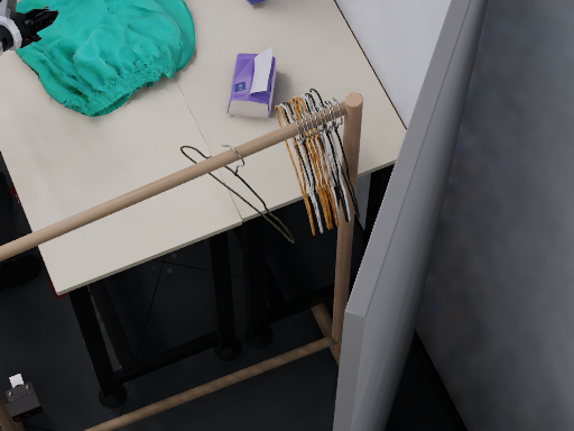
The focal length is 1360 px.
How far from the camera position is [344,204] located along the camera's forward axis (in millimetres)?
2540

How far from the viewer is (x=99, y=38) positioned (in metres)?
2.886

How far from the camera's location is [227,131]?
2842 millimetres

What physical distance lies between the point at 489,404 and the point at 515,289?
528mm

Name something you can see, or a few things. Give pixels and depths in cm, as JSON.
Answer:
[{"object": "small purple tissue pack", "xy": [246, 83], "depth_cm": 282.0}]

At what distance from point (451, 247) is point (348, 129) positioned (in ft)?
1.511

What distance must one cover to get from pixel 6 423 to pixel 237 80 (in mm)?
900

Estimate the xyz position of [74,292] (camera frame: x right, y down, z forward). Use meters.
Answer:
(-0.436, 0.158, 2.787)

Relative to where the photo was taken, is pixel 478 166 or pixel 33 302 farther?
pixel 33 302

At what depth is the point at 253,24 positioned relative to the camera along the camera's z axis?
2969 millimetres

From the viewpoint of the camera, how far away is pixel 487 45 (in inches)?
89.03

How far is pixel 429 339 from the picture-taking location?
330.0cm

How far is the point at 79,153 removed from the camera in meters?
2.818

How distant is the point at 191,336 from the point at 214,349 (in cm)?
7.3

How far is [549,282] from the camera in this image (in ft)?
7.837

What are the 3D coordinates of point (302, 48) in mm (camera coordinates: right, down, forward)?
(33, -360, 2939)

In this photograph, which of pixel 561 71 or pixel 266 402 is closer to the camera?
pixel 561 71

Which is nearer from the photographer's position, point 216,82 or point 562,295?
point 562,295
